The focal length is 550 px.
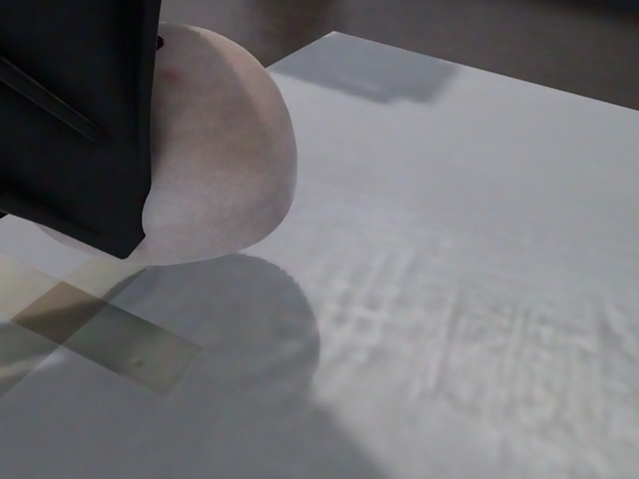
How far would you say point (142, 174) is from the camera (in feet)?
0.454

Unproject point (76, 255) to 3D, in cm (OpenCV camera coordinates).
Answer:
(-10.7, 0.7, 24.3)

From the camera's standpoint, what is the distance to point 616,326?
0.805 feet

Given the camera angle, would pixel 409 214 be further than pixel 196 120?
Yes

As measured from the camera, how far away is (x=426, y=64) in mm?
489

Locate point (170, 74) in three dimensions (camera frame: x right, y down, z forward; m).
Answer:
(-0.041, -0.045, 0.151)

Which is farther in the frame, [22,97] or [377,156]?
[377,156]

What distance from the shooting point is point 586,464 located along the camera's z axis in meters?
0.188

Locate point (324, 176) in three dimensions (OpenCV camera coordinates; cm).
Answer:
(0.3, -3.6, 31.9)

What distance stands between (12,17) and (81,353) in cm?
13.3

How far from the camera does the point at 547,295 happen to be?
25.7 centimetres

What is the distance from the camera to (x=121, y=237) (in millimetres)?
146

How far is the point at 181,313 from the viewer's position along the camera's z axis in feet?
0.731

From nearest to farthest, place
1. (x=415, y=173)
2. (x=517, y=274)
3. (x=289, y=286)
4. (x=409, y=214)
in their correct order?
(x=289, y=286) → (x=517, y=274) → (x=409, y=214) → (x=415, y=173)

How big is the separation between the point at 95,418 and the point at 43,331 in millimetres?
47

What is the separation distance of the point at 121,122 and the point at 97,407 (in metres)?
0.105

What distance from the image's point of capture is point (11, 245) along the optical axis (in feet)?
0.798

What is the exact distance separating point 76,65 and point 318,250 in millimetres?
163

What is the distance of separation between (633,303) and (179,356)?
0.681 ft

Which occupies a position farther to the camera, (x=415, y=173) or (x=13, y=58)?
(x=415, y=173)

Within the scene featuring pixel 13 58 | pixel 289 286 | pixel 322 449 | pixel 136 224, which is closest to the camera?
pixel 13 58

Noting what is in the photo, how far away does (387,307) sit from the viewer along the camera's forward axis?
0.783 feet

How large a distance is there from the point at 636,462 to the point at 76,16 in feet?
0.708
